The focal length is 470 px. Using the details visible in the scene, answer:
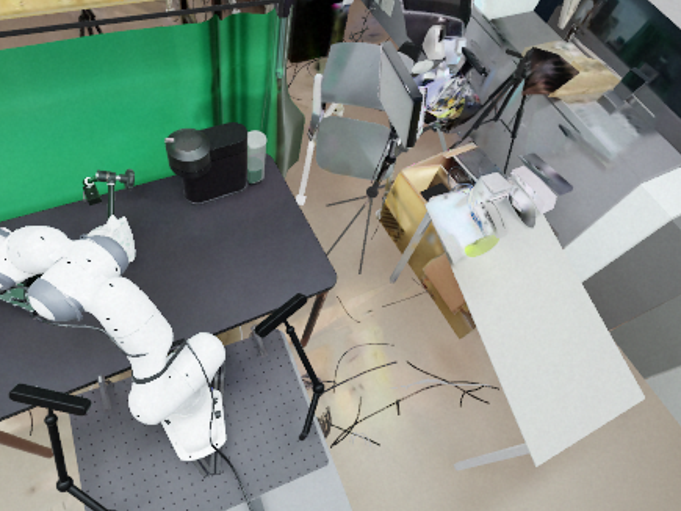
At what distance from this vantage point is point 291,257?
1.779m

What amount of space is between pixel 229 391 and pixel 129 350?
54.7 cm

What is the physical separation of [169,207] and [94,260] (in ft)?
2.739

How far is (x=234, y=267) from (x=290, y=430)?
0.613 m

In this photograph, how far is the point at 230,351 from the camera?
5.082ft

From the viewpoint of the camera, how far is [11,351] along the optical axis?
142.6cm

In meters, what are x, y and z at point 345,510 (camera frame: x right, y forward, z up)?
(0.013, 1.395, -0.764)

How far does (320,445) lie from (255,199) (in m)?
0.965

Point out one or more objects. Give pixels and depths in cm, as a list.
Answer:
- translucent water tank [259, 157]: 177.5 cm
- black coffee machine [213, 171]: 169.4 cm

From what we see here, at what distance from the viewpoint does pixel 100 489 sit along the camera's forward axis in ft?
4.241

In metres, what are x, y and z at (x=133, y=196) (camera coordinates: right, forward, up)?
(-0.801, 1.781, 0.227)

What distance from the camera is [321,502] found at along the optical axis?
139.4 centimetres

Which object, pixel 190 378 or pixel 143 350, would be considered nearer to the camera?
pixel 143 350

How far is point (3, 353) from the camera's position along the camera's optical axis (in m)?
1.420

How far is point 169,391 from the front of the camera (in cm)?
105.6

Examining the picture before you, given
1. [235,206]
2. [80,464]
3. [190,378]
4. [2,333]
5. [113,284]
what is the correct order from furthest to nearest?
[235,206]
[2,333]
[80,464]
[190,378]
[113,284]

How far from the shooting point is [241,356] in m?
1.548

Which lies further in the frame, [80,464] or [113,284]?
[80,464]
